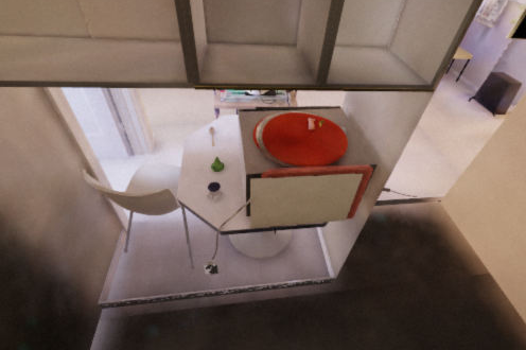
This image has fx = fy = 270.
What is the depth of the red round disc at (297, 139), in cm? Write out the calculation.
True size ≈ 37.7 cm
Edge pixels: (262, 134), (347, 146)
Size in the image = √((347 − 262)² + (146 − 134)²) = 86 px
Depth = focal length × true size ÷ size in the image = 270 × 37.7 ÷ 86 = 118.4 cm
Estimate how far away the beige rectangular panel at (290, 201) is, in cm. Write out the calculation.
True size ≈ 44.8 cm
Edge pixels: (250, 203), (354, 198)
Size in the image = √((354 − 250)² + (203 − 198)²) = 104 px
Depth = focal length × true size ÷ size in the image = 270 × 44.8 ÷ 104 = 116.3 cm
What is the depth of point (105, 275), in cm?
159.8
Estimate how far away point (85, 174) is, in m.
1.277
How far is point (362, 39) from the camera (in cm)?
98.7
